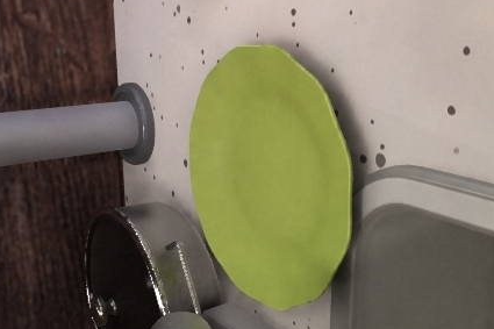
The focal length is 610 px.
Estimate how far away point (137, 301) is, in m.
0.28
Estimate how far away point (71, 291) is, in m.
0.35
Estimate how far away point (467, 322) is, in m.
0.24
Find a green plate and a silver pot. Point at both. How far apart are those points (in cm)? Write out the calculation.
Green plate: at (287, 184), depth ≈ 22.3 cm
Silver pot: at (181, 254), depth ≈ 26.0 cm
Difference across the image ≈ 5.2 cm
Depth difference = 26.0 - 22.3 = 3.7 cm
Distance = √(difference across the image² + depth difference²) = √(5.2² + 3.7²) = 6.4 cm
